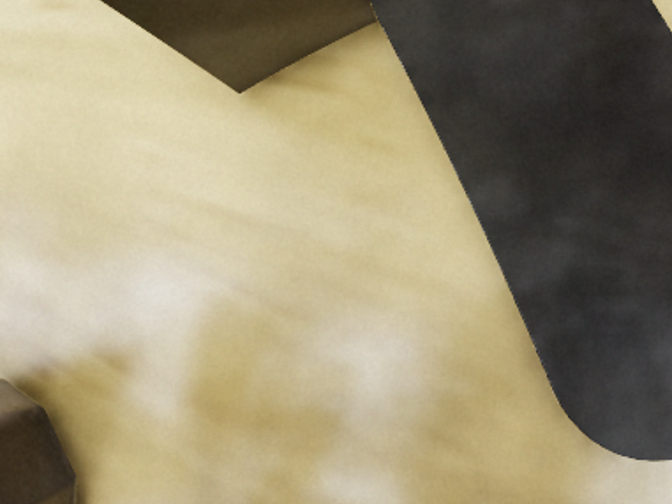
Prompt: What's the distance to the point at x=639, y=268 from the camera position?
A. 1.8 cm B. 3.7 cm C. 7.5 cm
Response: C. 7.5 cm

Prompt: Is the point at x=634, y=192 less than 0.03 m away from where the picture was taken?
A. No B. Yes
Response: A. No

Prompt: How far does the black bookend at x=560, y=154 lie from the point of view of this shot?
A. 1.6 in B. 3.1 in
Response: B. 3.1 in

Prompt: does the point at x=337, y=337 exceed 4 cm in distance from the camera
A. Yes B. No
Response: A. Yes

